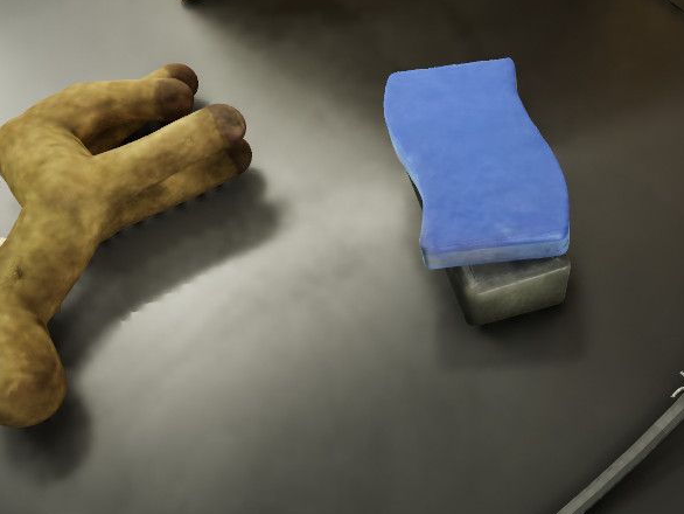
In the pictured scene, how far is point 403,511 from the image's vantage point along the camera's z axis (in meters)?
0.333

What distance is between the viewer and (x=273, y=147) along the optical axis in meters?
0.458

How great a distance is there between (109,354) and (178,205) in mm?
95

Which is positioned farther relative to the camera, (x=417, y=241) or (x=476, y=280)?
(x=417, y=241)

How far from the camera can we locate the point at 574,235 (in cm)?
40.4

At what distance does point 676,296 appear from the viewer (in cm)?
37.9

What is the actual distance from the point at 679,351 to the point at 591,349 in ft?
0.129

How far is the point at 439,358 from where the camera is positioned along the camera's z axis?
37.2 cm

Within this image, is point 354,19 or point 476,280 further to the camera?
point 354,19

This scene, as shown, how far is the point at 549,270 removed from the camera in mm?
359

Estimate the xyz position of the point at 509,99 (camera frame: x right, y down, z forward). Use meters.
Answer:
(0.083, -0.078, 0.391)

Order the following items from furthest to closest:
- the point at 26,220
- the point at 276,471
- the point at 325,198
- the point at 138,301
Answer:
the point at 325,198 > the point at 138,301 > the point at 26,220 > the point at 276,471

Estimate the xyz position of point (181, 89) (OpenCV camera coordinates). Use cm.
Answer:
(-8.7, -9.1, 42.7)

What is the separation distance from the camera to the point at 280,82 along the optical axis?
48.9cm

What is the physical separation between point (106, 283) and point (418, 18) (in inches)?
10.25

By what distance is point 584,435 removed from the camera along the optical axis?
0.344 m

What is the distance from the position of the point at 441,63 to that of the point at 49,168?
24.0 cm
